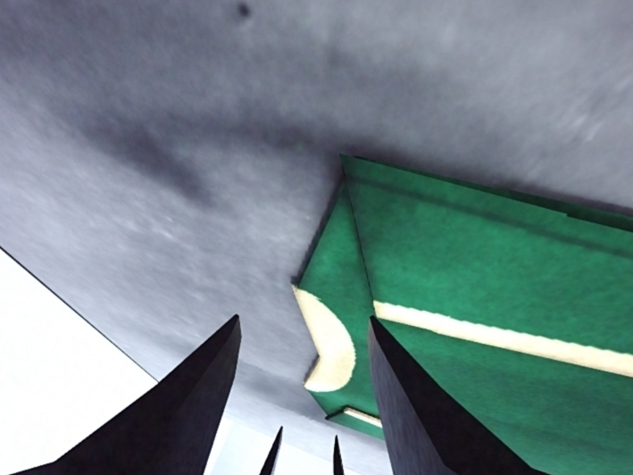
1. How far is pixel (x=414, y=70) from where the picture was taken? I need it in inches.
2.9 inches
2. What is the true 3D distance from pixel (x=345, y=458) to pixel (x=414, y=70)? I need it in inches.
25.8 inches
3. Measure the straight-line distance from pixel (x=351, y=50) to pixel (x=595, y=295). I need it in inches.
3.8 inches
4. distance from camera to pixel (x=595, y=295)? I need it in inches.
3.6 inches
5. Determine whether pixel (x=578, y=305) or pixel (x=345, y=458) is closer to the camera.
Pixel (x=578, y=305)
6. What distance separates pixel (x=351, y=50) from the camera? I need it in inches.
3.0 inches
